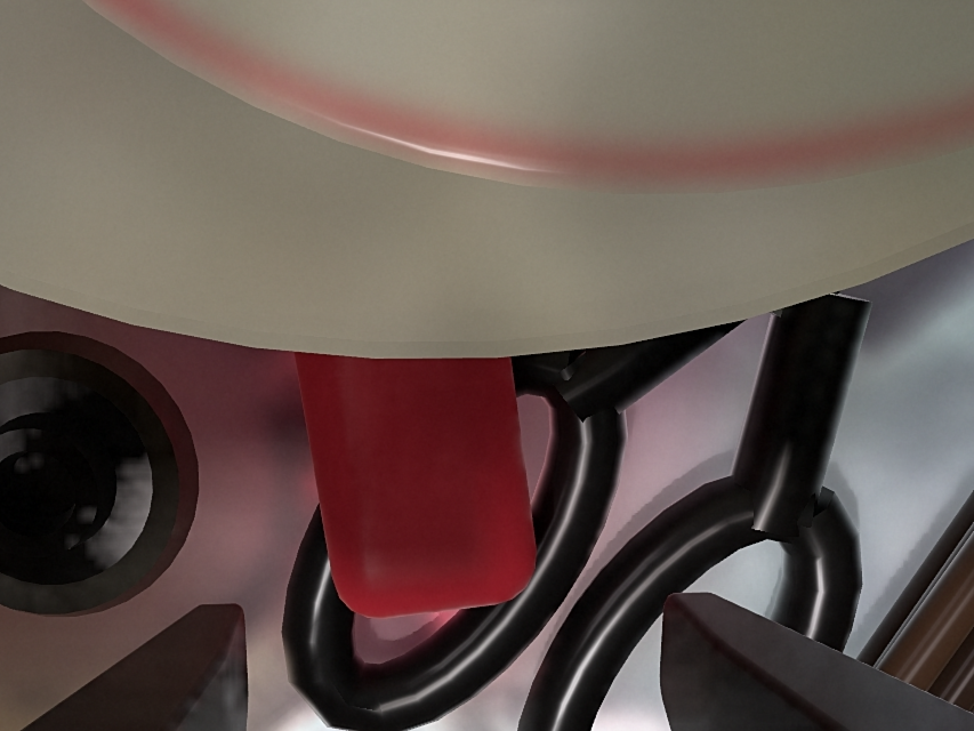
In the gripper frame, the vertical correction needed to align with the spot at pixel (280, 219) is 4 centimeters up.
To be level with the black handled scissors located at (795, 500), the gripper must still advance 4 centimeters.
Counting only the direction the gripper points, the spot at pixel (970, 677) is ahead of the jaw tips by 3 centimeters.
